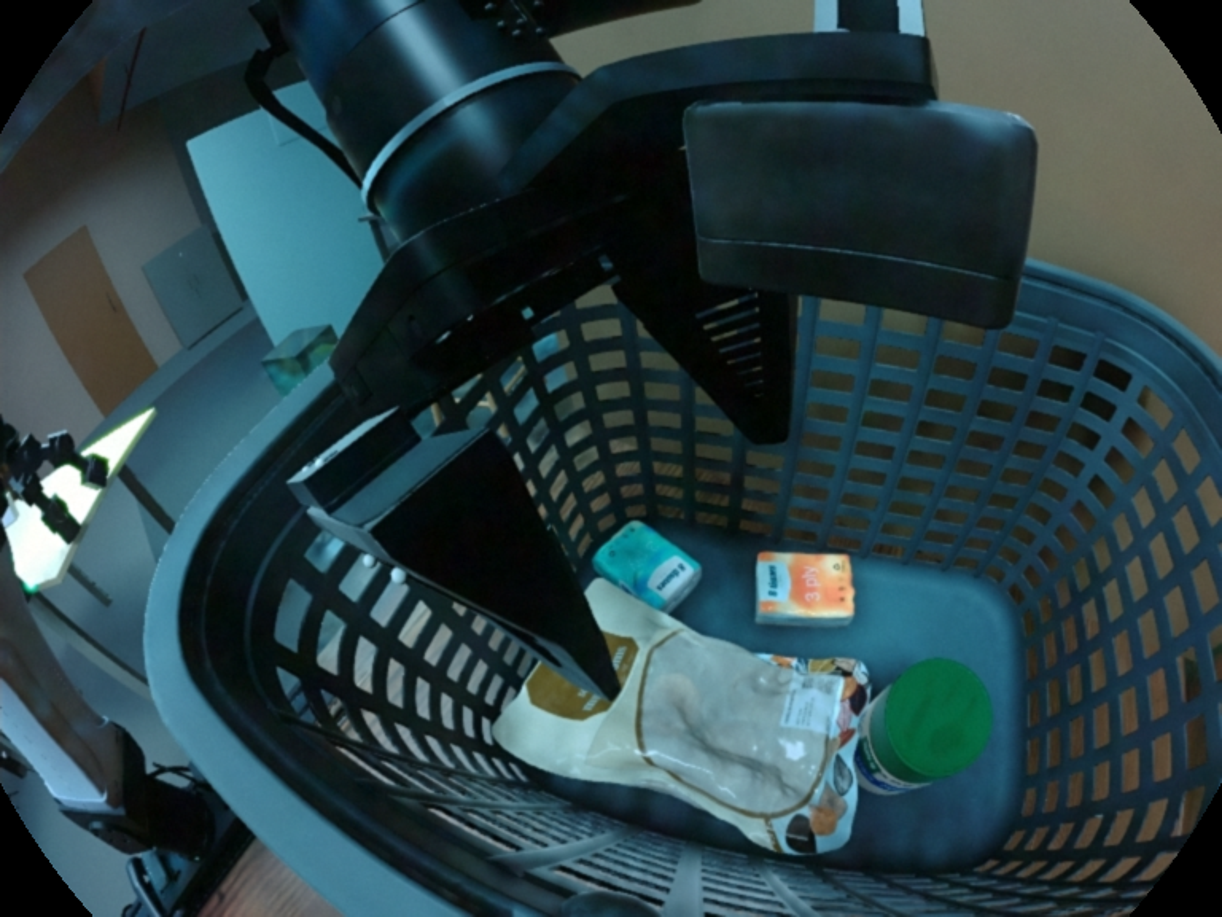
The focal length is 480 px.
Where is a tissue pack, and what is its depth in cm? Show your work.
Location: (657, 559)
Endpoints: (610, 539), (686, 596)
Apparent size = √((686 - 610)² + (596 - 539)²) = 95 px
Real size ≈ 7.4 cm
Distance from the camera = focal length · real size / apparent size = 480 · 7.4 / 95 = 37.4 cm
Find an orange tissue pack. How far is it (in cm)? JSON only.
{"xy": [804, 591], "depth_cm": 31.1}
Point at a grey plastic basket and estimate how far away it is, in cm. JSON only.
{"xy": [366, 822], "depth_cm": 6.1}
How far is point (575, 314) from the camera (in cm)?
28.0
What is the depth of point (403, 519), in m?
0.049
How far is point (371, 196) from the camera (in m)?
0.086
